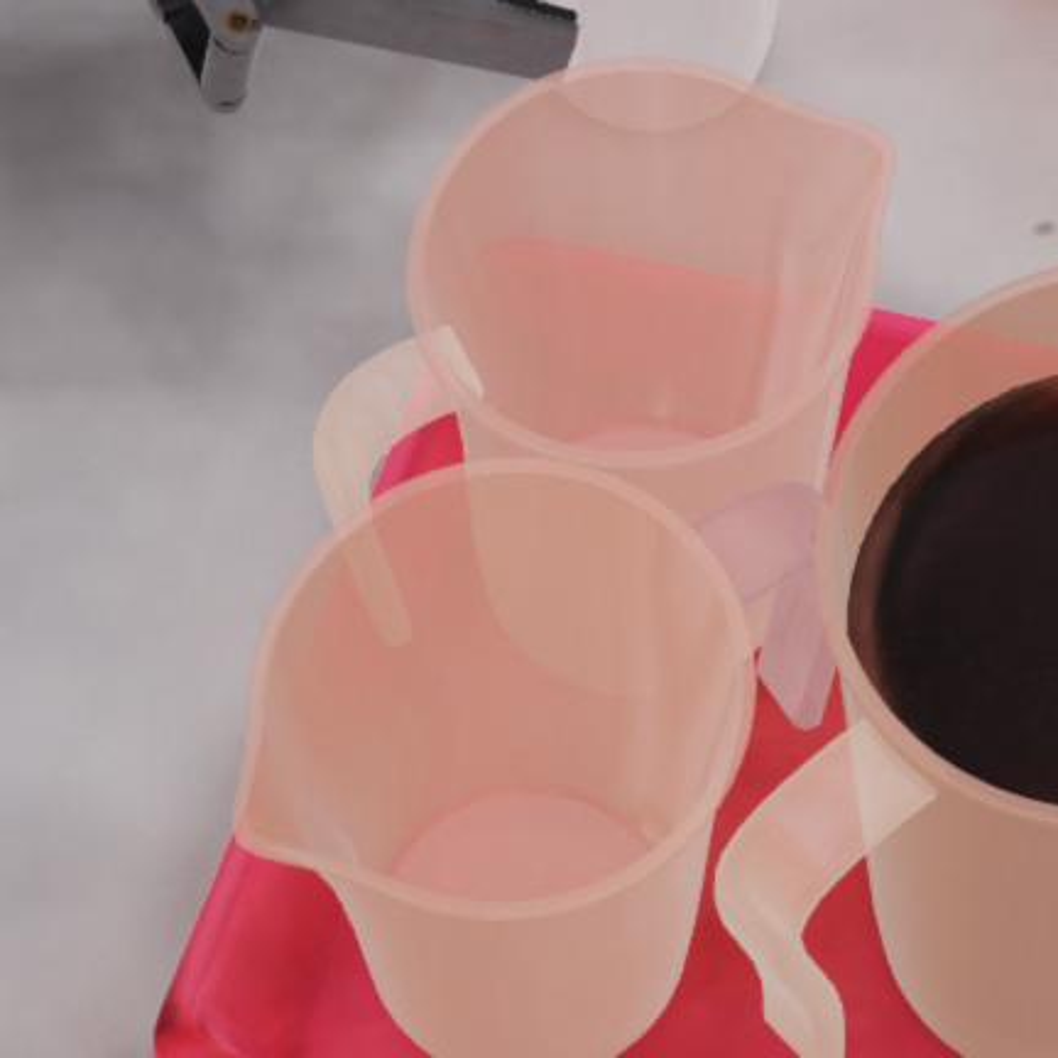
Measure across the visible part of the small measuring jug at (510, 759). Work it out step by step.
True span: about 9.2 cm
Endpoints: (245, 736), (734, 779)
Span in pixels = sqrt((734 - 245)^2 + (779 - 736)^2) = 491 px
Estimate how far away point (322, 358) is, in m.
1.01
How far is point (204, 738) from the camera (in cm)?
96.7
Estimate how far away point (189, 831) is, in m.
0.96
